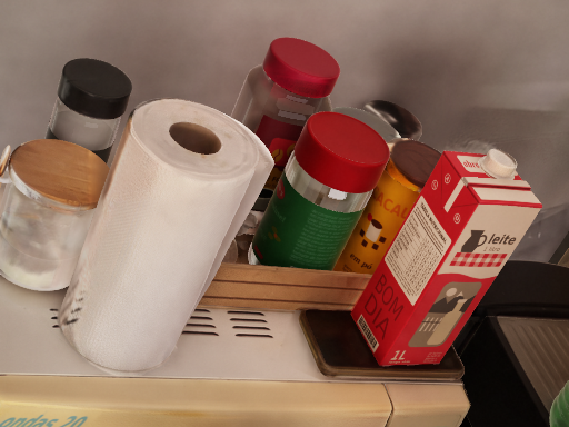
The span of the white paper towel roll from edge to edge is 11.4 cm.
The maximum extent of the white paper towel roll is roughly 22.7 cm.
Straight-line distance, the red jar lid located at [348, 151] to the jar located at [302, 219]: 7.6 cm.
For the red milk carton located at [412, 308], the width is 9.5 cm.
The true width of the red jar lid located at [348, 151] is 8.1 cm.
